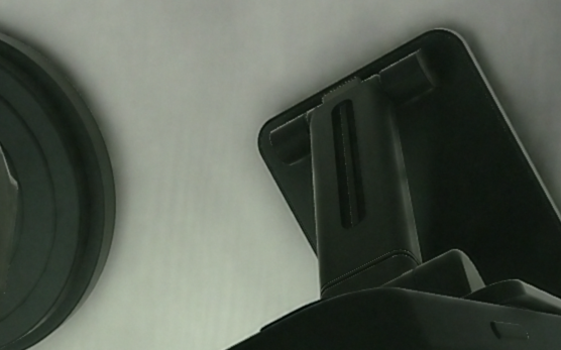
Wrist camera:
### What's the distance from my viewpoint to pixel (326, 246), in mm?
Estimated at 262 millimeters.

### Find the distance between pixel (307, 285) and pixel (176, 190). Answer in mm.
Straight line: 52 millimeters.

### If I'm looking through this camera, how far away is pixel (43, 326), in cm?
Pixel (43, 326) sits about 36.3 centimeters away.

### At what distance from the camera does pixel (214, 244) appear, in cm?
That's 35.5 centimeters.

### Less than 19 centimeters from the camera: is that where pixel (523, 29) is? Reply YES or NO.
NO

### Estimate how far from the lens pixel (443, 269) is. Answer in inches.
About 9.1 inches.

